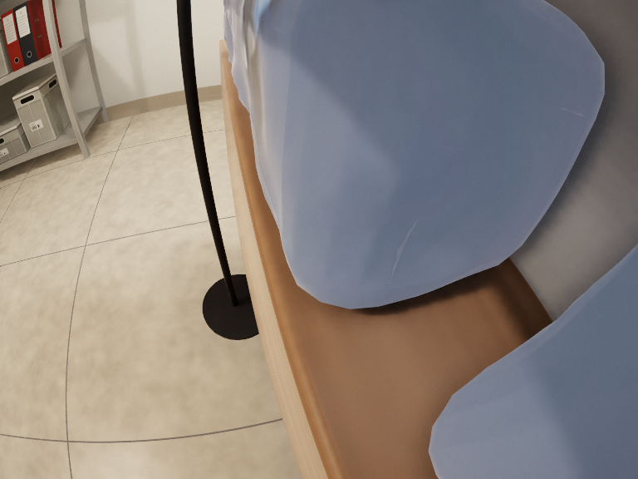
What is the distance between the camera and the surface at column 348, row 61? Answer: Around 36mm
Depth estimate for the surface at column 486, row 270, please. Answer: Around 105mm
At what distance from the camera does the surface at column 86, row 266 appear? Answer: Around 698mm
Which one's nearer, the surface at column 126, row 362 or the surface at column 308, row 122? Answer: The surface at column 308, row 122
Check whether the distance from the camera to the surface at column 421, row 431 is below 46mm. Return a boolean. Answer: False
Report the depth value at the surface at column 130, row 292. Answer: Around 670mm
